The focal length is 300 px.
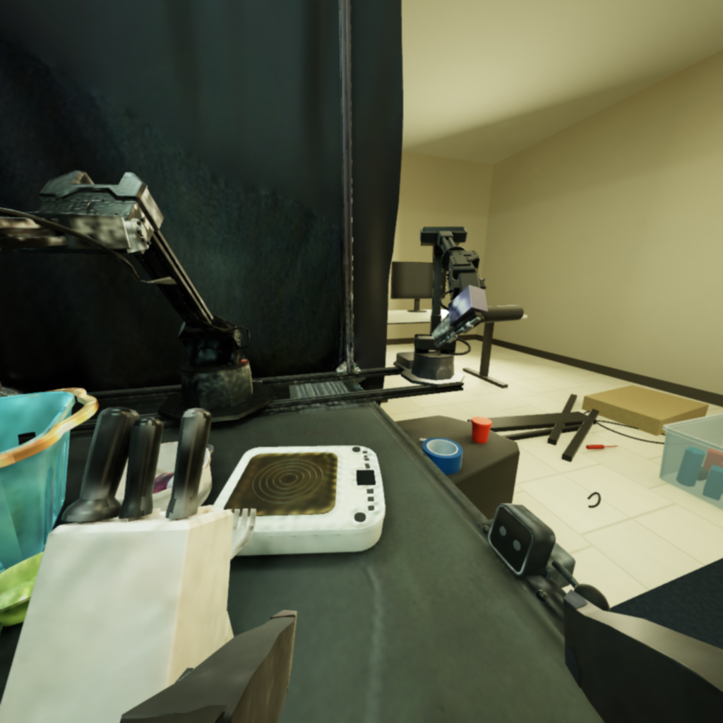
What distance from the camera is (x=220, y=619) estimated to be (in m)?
0.19

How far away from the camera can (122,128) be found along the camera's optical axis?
58.9cm

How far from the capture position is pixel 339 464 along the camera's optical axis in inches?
15.28

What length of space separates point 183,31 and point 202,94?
10.1cm

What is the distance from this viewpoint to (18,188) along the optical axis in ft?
1.83

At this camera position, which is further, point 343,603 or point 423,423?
point 423,423

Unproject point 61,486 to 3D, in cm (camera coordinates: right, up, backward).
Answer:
(-33.3, -13.9, -33.6)

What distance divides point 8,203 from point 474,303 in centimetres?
84.7

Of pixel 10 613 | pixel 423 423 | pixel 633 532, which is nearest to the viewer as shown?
pixel 10 613

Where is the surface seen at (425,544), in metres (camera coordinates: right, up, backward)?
(0.066, -0.188, -0.312)

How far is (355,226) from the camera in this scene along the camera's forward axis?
76.6 centimetres

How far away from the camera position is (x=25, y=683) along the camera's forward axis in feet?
0.43

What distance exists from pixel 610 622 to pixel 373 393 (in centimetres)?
62.1

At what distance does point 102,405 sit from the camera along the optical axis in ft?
2.15

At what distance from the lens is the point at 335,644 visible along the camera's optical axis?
0.23m

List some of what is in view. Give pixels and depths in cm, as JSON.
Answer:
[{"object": "toy fork", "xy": [238, 544], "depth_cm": 22.6}, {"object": "toy kitchen knife", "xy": [141, 509], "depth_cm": 16.5}, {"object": "black handle", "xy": [103, 447], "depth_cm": 16.9}]

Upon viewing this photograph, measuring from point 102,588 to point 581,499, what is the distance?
187.9cm

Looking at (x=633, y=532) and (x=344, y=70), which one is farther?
(x=633, y=532)
